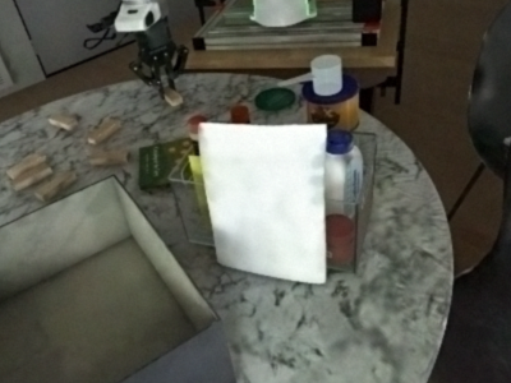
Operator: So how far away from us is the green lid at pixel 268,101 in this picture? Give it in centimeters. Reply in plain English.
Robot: The depth is 98.9 cm.
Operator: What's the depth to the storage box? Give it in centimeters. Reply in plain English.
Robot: Maybe 64.2 cm.
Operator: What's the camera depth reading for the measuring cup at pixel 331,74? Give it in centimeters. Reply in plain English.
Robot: I'd estimate 70.2 cm.
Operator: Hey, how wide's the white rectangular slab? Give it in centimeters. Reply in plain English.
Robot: About 14.4 cm across.
